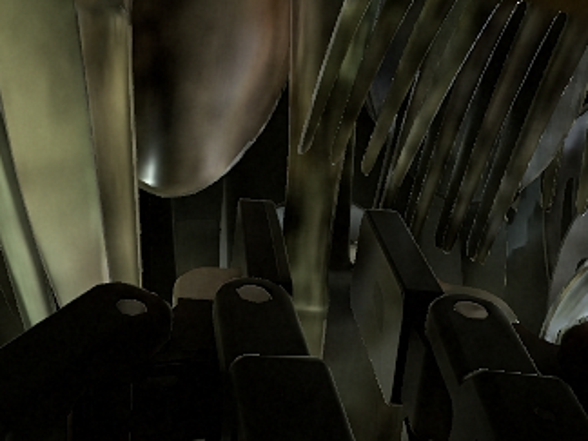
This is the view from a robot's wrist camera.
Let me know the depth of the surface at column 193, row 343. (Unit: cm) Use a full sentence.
Along the camera's viewing axis, the surface at column 193, row 343 is 12.0 centimetres out.
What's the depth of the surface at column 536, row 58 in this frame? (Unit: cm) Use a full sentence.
The surface at column 536, row 58 appears at a camera distance of 16.7 centimetres.
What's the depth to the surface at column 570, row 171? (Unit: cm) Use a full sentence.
The camera sees the surface at column 570, row 171 at a depth of 20.7 centimetres.
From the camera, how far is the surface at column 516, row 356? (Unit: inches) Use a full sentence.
The estimated depth of the surface at column 516, row 356 from the camera is 4.7 inches.
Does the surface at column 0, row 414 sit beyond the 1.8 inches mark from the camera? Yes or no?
yes
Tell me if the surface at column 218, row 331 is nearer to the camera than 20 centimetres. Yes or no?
yes
